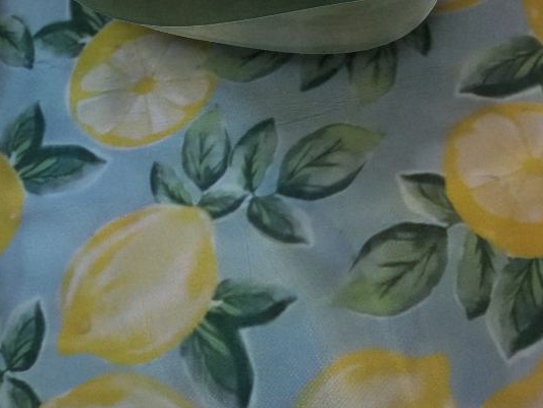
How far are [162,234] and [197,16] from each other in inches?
4.78

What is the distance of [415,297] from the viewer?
0.984ft

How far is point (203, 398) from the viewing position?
0.994 feet

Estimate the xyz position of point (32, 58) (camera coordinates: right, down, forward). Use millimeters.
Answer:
(-127, -77, 369)

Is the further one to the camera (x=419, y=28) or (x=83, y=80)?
(x=83, y=80)

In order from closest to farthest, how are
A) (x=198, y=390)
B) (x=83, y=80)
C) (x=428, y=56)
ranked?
(x=198, y=390), (x=428, y=56), (x=83, y=80)

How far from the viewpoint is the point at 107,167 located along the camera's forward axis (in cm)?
34.3

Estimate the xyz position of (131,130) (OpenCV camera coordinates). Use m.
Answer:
(-0.070, -0.037, 0.347)

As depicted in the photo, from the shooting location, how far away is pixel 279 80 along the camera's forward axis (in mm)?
341

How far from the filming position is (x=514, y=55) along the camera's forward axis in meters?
0.324

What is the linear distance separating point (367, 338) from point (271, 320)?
0.043 meters

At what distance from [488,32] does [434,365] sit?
16.0cm

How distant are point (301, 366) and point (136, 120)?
147mm

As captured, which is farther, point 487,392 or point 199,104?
point 199,104

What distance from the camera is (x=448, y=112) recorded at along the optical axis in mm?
322

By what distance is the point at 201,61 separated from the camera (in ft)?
1.152

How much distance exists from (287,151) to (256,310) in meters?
0.077

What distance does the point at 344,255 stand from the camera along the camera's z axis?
311 mm

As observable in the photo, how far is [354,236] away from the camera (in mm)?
312

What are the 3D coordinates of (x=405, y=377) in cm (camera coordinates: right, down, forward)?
(5.7, 7.4, 29.1)

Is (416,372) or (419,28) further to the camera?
(419,28)

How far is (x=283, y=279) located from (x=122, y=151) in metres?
0.105

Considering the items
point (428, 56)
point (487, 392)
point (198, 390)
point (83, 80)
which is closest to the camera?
point (487, 392)
